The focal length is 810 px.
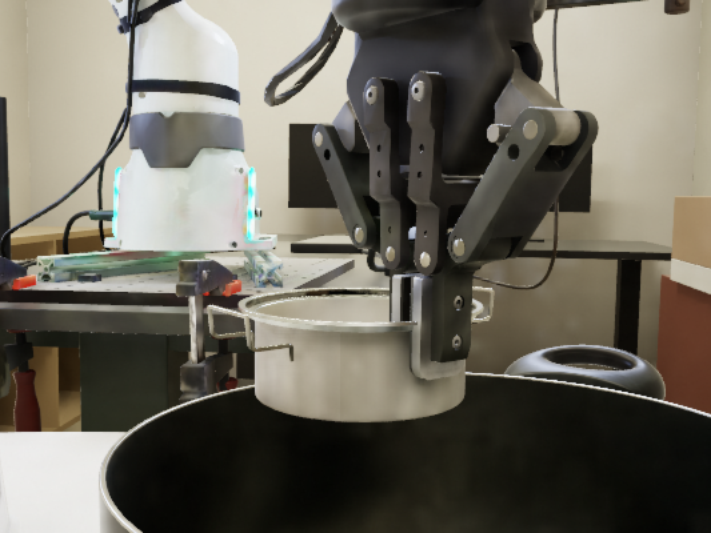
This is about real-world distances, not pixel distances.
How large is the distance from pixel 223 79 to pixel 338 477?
531 mm

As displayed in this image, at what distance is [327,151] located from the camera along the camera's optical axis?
12.84 inches

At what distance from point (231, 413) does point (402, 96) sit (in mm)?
167

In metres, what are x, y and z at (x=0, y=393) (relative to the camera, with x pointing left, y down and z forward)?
(0.310, 0.111, 0.700)

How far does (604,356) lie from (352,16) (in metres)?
0.254

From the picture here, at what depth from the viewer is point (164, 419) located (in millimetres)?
327

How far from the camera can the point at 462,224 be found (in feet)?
0.865

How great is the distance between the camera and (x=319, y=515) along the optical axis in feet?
1.309

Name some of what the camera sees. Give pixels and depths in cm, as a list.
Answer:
- short small steel pot (295, 365): 29.8 cm

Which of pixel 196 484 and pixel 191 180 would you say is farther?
pixel 191 180

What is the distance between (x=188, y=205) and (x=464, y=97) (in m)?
0.585

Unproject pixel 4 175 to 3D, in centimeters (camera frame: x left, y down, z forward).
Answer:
(44.9, -11.7, 102.5)

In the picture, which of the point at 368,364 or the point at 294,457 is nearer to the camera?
the point at 368,364

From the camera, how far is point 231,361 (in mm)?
733

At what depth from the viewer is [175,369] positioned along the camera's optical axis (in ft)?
2.577

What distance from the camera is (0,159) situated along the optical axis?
1.020m

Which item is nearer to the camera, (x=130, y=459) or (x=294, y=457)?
(x=130, y=459)

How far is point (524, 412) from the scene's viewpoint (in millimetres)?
397
